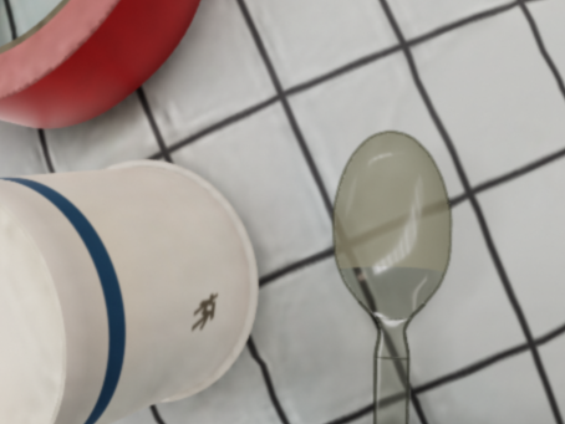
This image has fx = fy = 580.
Measured from the camera, the farther of the white paper cup at (x=122, y=302) and the clear spoon at (x=411, y=254) is the clear spoon.
The point at (x=144, y=341) has a depth from the camera of 4.2in.
The distance from the white paper cup at (x=122, y=302) to the point at (x=176, y=179) is 2.5in.
The vector from the point at (x=177, y=399) to the point at (x=161, y=258) has a length of 2.6in.
Between the point at (x=161, y=258) and the point at (x=67, y=330), the nearer to the camera turns out to be the point at (x=67, y=330).
The point at (x=96, y=422) and the clear spoon at (x=411, y=254) are 3.3in apart.
Checking the point at (x=46, y=57) against the point at (x=96, y=422), the one with less depth is the point at (x=96, y=422).
